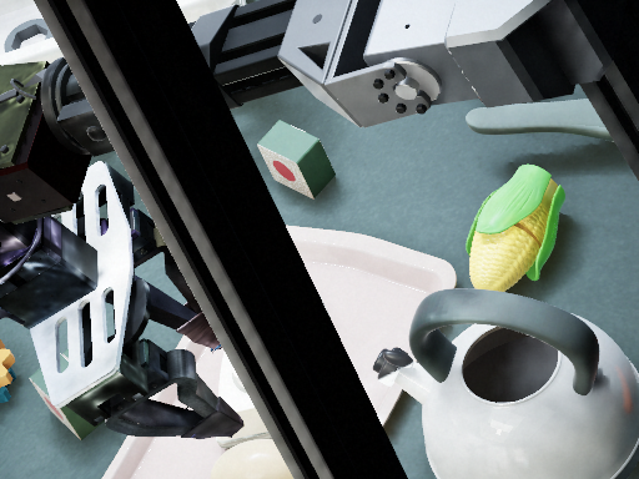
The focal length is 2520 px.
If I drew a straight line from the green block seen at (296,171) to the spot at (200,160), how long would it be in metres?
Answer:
0.99 metres
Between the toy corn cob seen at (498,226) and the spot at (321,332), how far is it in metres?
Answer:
0.86 metres
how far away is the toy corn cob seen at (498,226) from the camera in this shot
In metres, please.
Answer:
1.45 metres
